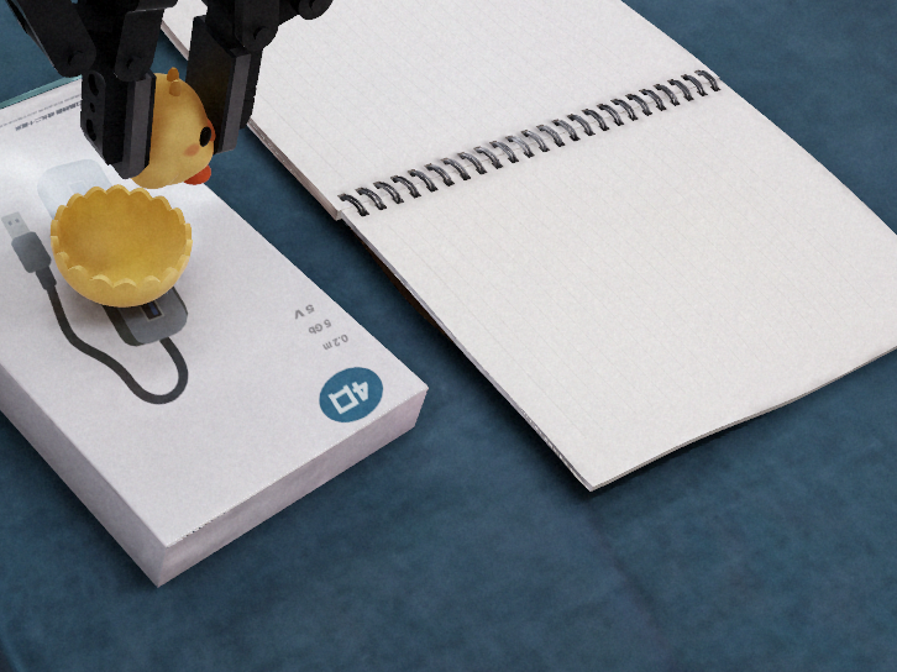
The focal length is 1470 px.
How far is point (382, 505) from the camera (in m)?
0.472
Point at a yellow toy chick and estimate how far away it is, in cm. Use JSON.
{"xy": [182, 110], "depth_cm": 42.8}
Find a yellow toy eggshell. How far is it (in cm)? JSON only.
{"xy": [113, 251], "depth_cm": 49.5}
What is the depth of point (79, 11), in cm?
39.5
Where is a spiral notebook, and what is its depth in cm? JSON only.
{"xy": [494, 93], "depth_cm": 61.3}
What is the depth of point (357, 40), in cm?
63.2
